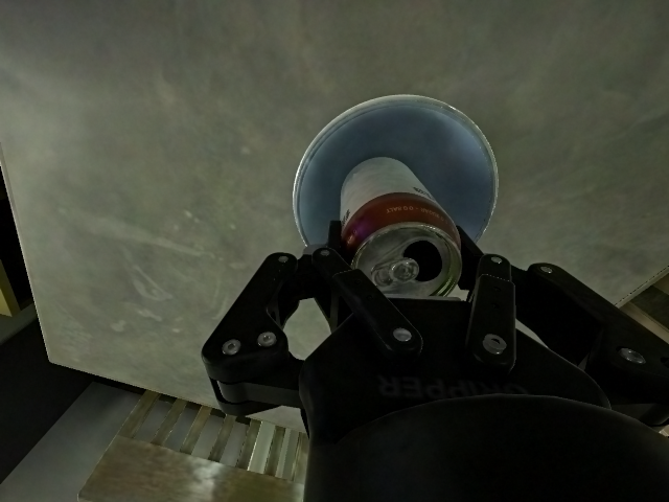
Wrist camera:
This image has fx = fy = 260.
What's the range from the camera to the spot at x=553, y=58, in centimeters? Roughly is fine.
22cm
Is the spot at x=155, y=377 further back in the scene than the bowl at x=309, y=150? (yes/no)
yes
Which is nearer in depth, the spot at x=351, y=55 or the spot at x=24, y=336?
the spot at x=351, y=55
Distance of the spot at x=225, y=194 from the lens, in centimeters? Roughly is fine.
30cm
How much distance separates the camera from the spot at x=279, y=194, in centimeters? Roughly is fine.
29cm
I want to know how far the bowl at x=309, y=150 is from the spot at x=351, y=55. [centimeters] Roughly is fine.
11cm
